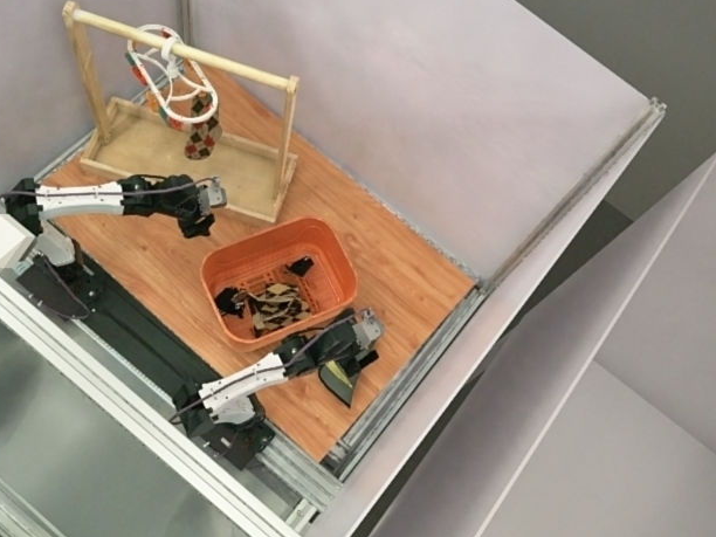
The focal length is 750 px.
[request] In the actual world, the orange plastic basket at pixel (267,260) is how far from the argyle sock at pixel (245,295)?
[reply] 0.14 metres
[request] What depth would a depth sensor at the camera report for the orange plastic basket at pixel (267,260)?
[reply] 2.14 metres
[request] What's the distance to the wooden rack at pixel (130,125) from the camera position?
[reply] 2.22 metres
[request] If you measured straight from the white hanger at pixel (136,64) to the wooden rack at pixel (130,125) with a ruler, what would you get?
[reply] 0.44 metres
[request] Please report the distance between the lens and the white hanger at pixel (136,64).
[reply] 1.81 metres
